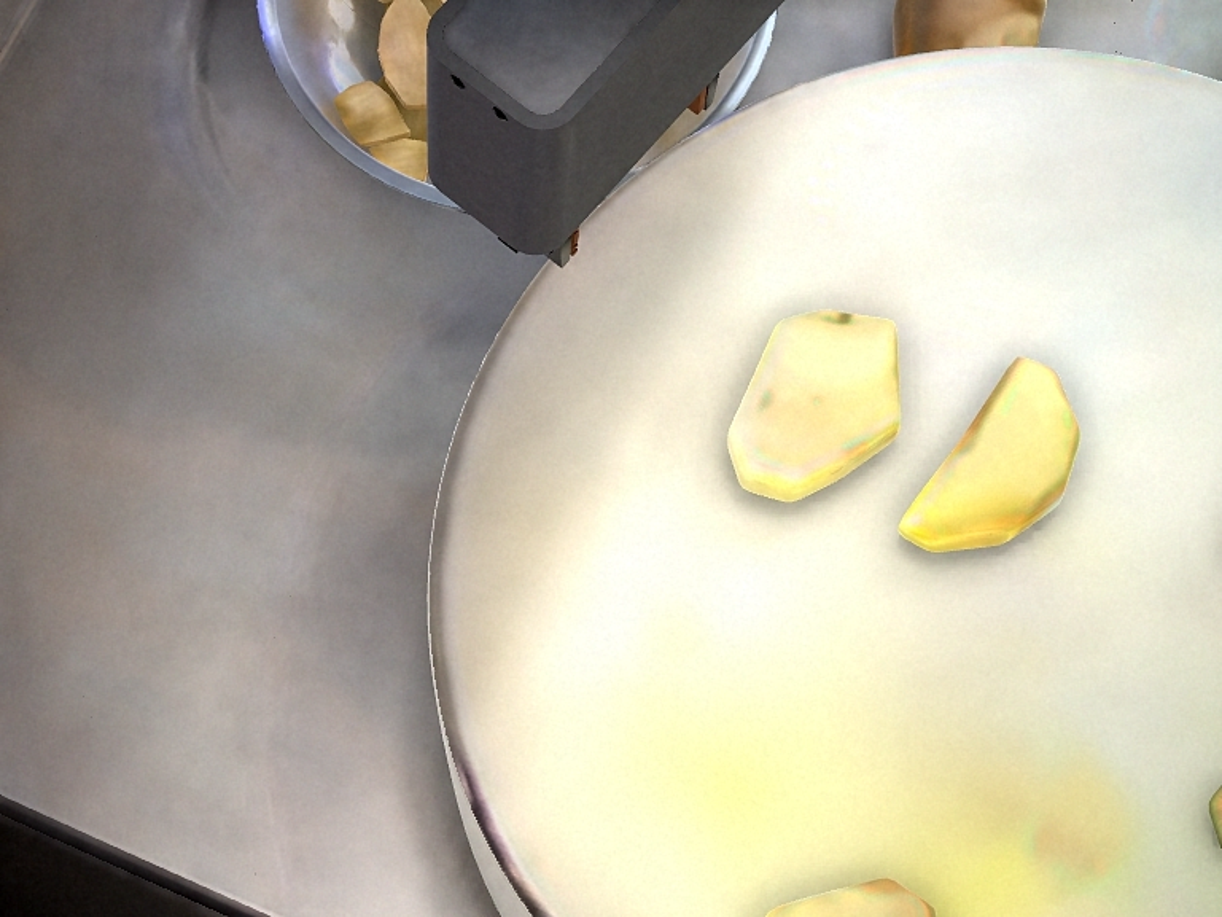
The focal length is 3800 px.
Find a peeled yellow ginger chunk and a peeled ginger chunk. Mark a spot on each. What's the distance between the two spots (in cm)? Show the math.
Peeled yellow ginger chunk: at (1003, 492), depth ≈ 117.9 cm
Peeled ginger chunk: at (831, 427), depth ≈ 118.1 cm
Difference across the image ≈ 5.7 cm
Depth difference = 118.1 - 117.9 = 0.2 cm
Straight-line distance = √(difference across the image² + depth difference²) = √(5.7² + 0.2²) = 5.7 cm
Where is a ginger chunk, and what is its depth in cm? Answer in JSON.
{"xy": [368, 109], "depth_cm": 130.4}
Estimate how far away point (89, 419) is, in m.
1.296
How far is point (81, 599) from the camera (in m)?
1.272
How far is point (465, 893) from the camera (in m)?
1.234
